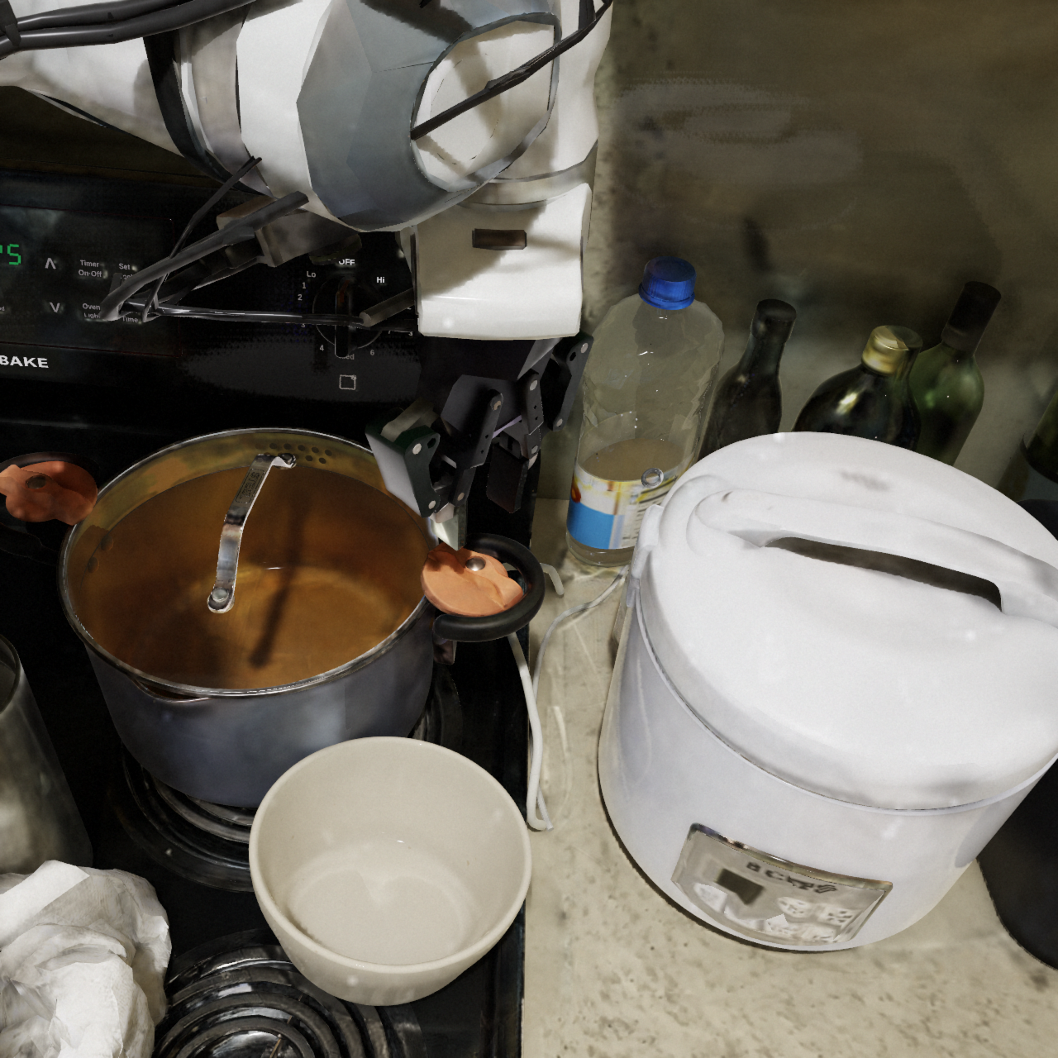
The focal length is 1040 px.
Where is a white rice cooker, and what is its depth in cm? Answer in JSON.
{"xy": [779, 781], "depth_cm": 53.7}
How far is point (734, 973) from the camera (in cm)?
67.0
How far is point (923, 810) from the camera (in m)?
0.53
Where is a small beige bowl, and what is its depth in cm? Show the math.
Position in the image: (416, 839)
Endpoints: (273, 932), (507, 792)
Apparent span = √((507 - 273)² + (932 - 792)²) = 273 px
Real span ≈ 15.6 cm
Distance from the camera = focal length · real span / apparent span = 1040 · 15.6 / 273 = 59.4 cm
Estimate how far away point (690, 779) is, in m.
0.59
